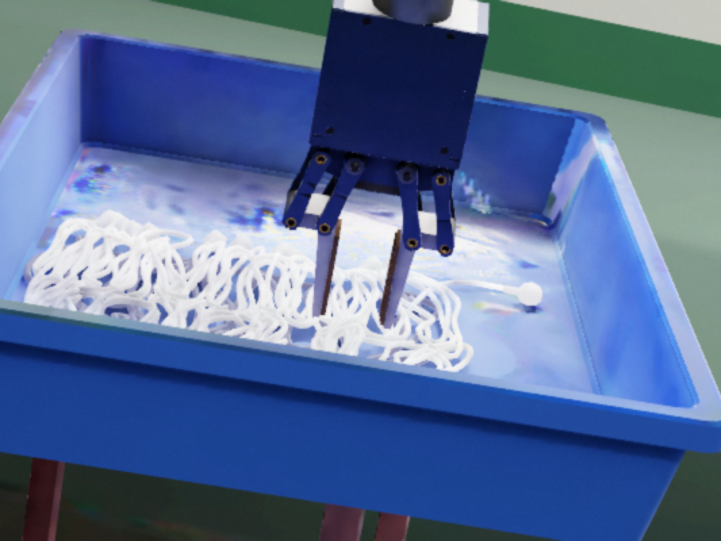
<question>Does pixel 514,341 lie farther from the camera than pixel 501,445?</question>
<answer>Yes.</answer>
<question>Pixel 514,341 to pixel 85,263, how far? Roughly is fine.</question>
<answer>Approximately 1ft.</answer>
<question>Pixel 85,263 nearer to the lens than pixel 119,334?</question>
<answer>No.</answer>
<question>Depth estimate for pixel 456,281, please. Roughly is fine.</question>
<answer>Approximately 5ft.</answer>
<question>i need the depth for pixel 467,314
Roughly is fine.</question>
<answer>Approximately 5ft.</answer>
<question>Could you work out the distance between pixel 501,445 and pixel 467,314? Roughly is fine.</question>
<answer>Approximately 1ft.</answer>
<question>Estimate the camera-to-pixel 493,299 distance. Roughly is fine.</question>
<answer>Approximately 5ft.</answer>
